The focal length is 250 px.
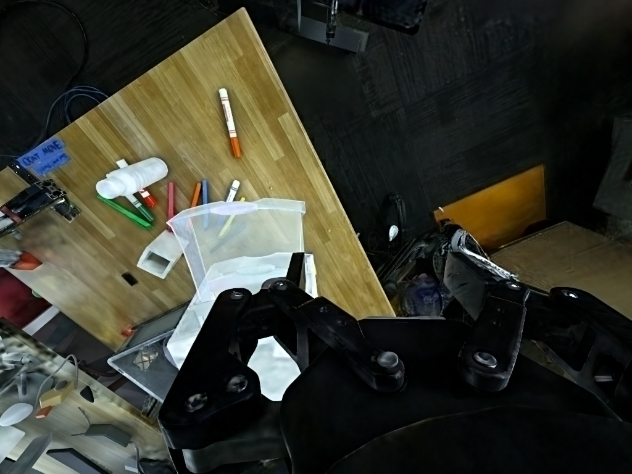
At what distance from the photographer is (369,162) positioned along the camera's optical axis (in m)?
1.371

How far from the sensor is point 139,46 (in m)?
1.097

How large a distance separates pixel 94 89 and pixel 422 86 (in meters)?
1.517

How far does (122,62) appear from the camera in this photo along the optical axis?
3.672 ft

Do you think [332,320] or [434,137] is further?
[434,137]

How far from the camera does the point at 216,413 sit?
0.200 feet

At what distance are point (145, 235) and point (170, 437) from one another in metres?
0.752

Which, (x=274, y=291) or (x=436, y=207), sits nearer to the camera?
(x=274, y=291)

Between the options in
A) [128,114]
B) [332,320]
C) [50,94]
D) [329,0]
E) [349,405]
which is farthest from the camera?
[50,94]

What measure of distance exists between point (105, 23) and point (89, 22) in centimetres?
6.3

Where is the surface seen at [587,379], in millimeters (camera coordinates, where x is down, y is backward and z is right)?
(50, -90, 95)

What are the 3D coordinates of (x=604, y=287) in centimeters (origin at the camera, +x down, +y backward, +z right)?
(25.5, -127.4, 144.4)

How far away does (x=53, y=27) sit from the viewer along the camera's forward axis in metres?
1.054

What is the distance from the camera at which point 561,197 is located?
5.008ft

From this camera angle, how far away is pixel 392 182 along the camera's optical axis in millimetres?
1430

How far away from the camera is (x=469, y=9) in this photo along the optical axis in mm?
1099

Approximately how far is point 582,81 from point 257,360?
1.893 meters
